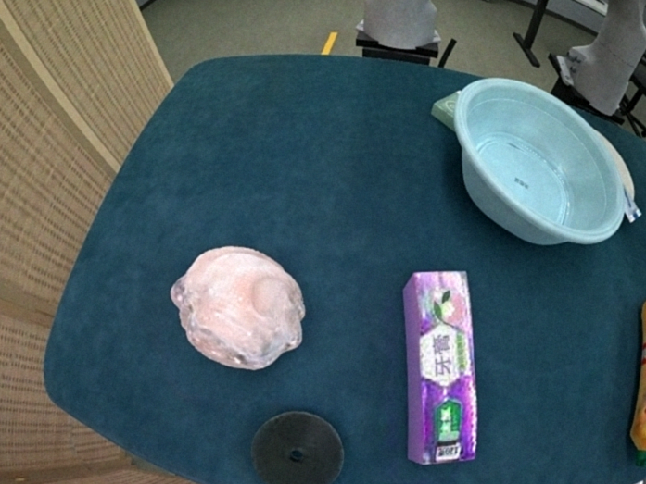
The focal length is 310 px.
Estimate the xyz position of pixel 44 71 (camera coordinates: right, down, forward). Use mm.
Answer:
(-709, -447, 460)

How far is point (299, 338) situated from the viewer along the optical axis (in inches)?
10.47

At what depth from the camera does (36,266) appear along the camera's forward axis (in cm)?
51.5

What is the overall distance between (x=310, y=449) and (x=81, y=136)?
951mm

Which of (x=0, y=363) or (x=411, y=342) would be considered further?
(x=0, y=363)

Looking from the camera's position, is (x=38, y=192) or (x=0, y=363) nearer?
(x=0, y=363)

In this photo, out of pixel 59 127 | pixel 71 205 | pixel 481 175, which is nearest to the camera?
pixel 481 175

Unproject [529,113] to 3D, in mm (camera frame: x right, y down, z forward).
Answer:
(313, -195, 359)

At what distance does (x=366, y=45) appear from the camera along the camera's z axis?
0.537 m

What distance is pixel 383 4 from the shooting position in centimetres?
45.2

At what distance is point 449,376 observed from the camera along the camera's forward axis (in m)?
0.238

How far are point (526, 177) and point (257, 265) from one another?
38.6 cm

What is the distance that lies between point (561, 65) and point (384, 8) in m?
0.479

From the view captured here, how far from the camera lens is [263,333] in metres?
0.237

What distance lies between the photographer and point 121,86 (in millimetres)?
778

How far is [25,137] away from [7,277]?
1.103ft

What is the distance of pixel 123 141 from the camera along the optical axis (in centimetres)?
85.2
